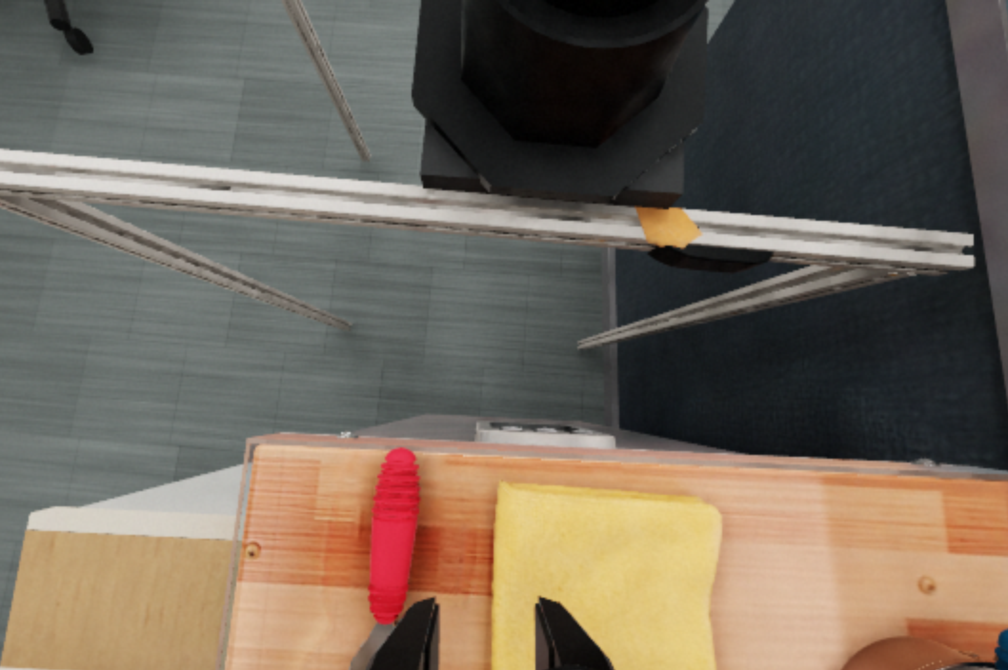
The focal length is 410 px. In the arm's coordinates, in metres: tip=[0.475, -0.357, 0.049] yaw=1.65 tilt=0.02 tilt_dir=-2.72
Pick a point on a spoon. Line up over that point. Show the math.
Spoon: at (383, 571)
Where the gripper would land: (484, 553)
Error right in the picture ~ -0.049 m
Error up in the picture ~ -0.003 m
Picture right, in the arm's axes = (cos(yaw), sin(yaw)) = (cos(1.65), sin(1.65)) = (-0.079, 0.997)
Picture up, in the arm's axes = (-sin(yaw), cos(yaw)) = (-0.997, -0.079)
Move = error right * picture right + error up * picture up = -0.049 * (-0.079, 0.997) + (-0.003) * (-0.997, -0.079) = (0.007, -0.049) m
New position = tip + move = (0.475, -0.357) + (0.007, -0.049) = (0.482, -0.406) m
Length of the move = sqrt(0.007**2 + (-0.049)**2) = 0.049 m
Lined up already (within 0.02 m)? 0.049 >= 0.02, so no
